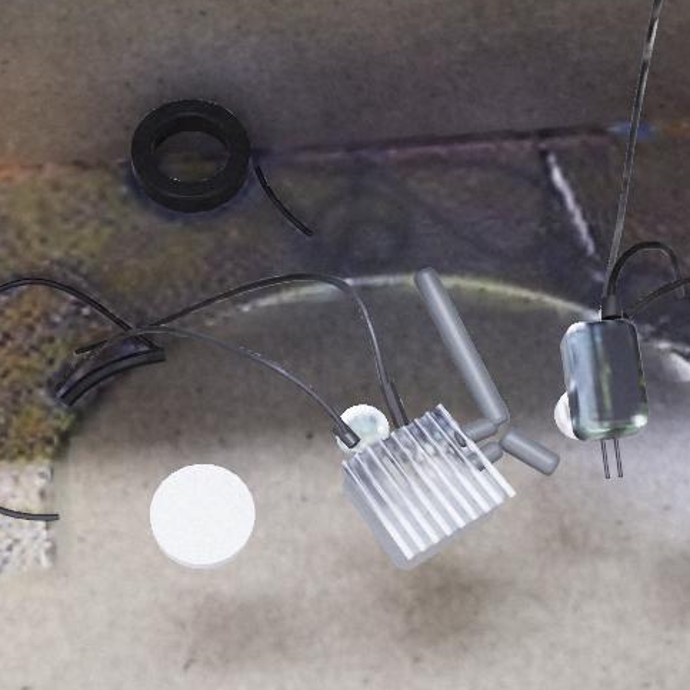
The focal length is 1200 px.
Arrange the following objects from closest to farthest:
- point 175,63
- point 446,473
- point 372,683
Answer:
point 446,473 → point 372,683 → point 175,63

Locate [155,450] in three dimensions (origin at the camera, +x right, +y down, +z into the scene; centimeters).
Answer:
(-18.6, 10.3, 116.4)

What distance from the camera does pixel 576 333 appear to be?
87.3 cm

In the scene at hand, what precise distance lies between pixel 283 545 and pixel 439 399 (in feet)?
0.72

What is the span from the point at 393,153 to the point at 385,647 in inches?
21.48

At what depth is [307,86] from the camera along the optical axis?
4.486ft

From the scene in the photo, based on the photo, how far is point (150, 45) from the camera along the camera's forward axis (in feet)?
4.51

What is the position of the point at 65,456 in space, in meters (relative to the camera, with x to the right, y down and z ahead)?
(-0.273, 0.108, 1.153)

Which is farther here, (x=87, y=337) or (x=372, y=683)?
(x=87, y=337)

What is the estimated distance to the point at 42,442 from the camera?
115.7 cm

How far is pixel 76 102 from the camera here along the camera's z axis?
1332mm

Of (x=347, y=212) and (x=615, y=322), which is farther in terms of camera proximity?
(x=347, y=212)

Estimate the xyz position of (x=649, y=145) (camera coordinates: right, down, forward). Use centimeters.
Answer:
(33.8, -22.2, 137.2)

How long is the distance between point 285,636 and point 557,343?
417 millimetres

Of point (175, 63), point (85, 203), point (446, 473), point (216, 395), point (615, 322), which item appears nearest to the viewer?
point (446, 473)

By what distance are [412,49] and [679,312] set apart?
0.43 meters

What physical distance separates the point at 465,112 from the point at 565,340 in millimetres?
553

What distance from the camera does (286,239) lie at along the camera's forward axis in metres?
1.28

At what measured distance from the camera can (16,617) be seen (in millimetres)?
1081

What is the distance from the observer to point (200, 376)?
1202mm

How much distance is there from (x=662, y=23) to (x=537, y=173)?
26.7 cm

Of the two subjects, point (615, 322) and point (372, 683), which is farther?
point (372, 683)

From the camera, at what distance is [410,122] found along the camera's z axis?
1.36 meters
